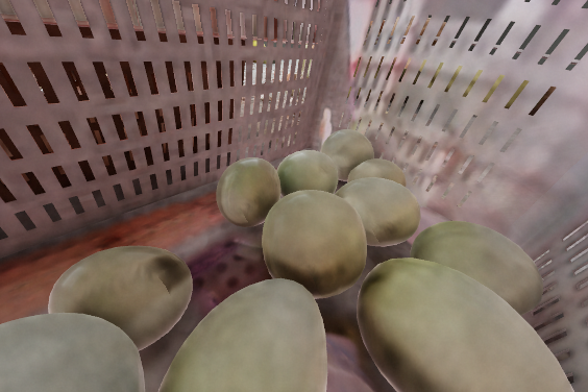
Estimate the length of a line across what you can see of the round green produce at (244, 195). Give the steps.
True size: about 7.2 cm
Opposite edges: (227, 221), (267, 161)
Apparent size = sqrt((267 - 227)^2 + (221 - 161)^2) = 72 px
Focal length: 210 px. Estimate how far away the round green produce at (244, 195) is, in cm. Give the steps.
Distance = focal length * true size / apparent size = 210 * 7.2 / 72 = 21.0 cm
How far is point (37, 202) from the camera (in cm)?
17.9
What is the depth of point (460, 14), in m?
0.215
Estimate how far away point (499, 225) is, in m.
0.250
